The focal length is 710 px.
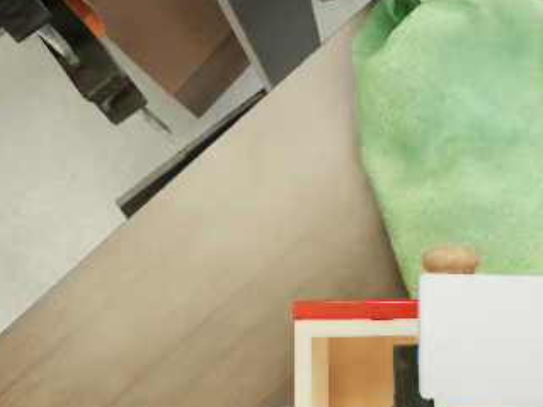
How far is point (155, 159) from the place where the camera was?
110.9 cm

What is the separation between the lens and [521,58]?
0.30 m

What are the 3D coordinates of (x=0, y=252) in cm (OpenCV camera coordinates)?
(-39.8, 7.5, 112.4)

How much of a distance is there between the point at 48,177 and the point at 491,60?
3.075ft

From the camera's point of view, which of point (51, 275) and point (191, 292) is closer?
point (191, 292)

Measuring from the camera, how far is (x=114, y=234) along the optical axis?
349 millimetres

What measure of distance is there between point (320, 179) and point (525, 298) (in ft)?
0.64

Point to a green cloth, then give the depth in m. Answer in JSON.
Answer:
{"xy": [470, 143], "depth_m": 0.310}

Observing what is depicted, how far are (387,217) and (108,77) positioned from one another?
0.15 m

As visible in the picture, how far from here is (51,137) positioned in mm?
1140

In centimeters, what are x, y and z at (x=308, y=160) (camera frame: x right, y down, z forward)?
(1.9, -2.0, 34.0)

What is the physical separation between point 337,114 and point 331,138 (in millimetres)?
12

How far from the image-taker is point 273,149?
0.34 metres

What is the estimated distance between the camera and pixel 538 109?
31.3 centimetres

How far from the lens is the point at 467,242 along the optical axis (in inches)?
12.35

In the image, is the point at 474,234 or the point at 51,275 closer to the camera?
the point at 474,234

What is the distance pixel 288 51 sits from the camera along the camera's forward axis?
2.534 feet
